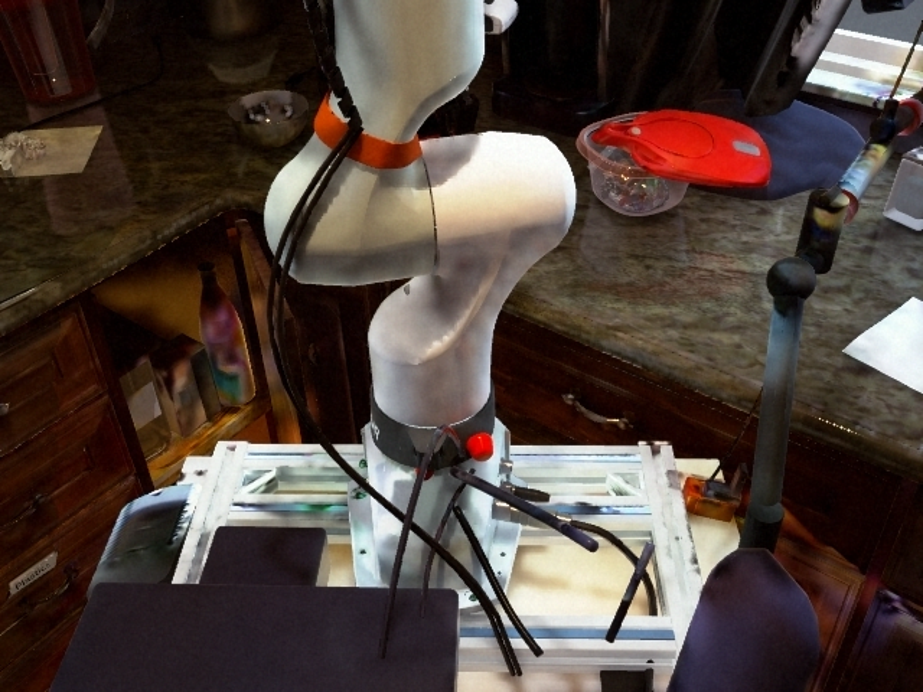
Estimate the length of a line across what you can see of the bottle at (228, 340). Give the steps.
True span ≈ 6.5 cm
Endpoints: (205, 345), (243, 337)
Span in pixels = √((243 − 205)² + (345 − 337)²) = 39 px
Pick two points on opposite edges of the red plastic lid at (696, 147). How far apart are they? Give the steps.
True span ≈ 22.6 cm
Endpoints: (594, 133), (769, 158)
Span in pixels = √((769 − 594)² + (158 − 133)²) = 177 px
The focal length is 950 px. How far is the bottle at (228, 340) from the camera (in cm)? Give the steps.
Depth = focal length × true span ÷ span in pixels = 950 × 6.5 ÷ 39 = 158.3 cm
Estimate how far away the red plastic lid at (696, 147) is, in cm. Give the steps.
Depth = focal length × true span ÷ span in pixels = 950 × 22.6 ÷ 177 = 121.3 cm
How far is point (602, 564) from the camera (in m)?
0.971
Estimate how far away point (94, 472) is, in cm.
138.4
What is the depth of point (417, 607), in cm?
80.2
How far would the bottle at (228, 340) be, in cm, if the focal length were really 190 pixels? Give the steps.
Depth = focal length × true span ÷ span in pixels = 190 × 6.5 ÷ 39 = 31.7 cm
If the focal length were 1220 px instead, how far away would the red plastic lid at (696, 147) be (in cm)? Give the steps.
Depth = focal length × true span ÷ span in pixels = 1220 × 22.6 ÷ 177 = 155.8 cm
